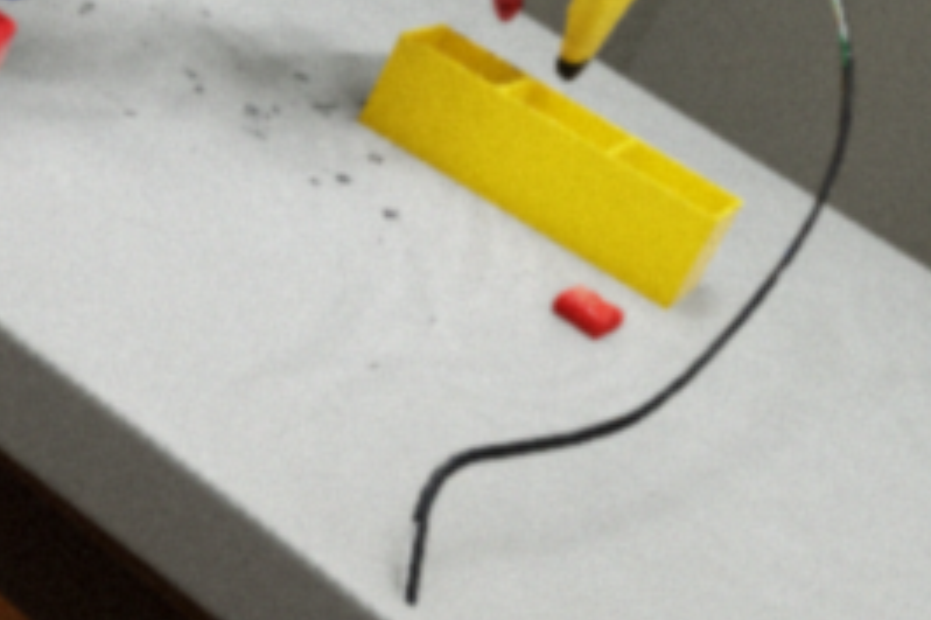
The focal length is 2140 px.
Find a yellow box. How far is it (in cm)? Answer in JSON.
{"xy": [593, 211], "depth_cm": 81.3}
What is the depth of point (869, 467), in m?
0.756
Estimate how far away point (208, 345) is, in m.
0.589
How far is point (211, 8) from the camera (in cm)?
88.9
